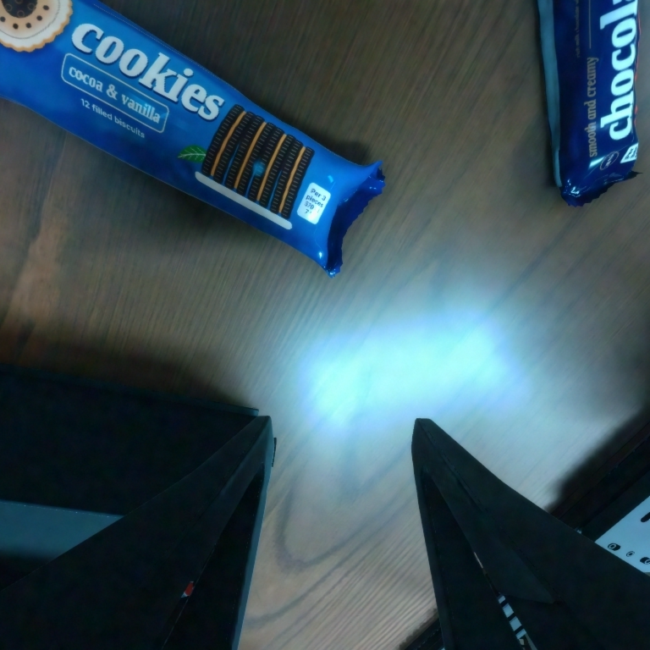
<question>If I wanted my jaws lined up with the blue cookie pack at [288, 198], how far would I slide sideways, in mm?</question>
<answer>left 23 millimetres</answer>
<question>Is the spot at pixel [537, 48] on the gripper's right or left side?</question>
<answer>right</answer>
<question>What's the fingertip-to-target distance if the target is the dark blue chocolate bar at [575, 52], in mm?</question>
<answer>185 millimetres</answer>
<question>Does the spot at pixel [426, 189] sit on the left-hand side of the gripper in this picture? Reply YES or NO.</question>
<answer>NO</answer>
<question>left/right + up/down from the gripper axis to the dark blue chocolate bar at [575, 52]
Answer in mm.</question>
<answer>right 98 millimetres / up 122 millimetres</answer>
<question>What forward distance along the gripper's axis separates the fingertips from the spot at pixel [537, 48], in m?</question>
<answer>0.113 metres</answer>
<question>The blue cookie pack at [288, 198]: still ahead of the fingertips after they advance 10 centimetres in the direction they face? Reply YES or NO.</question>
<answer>NO</answer>
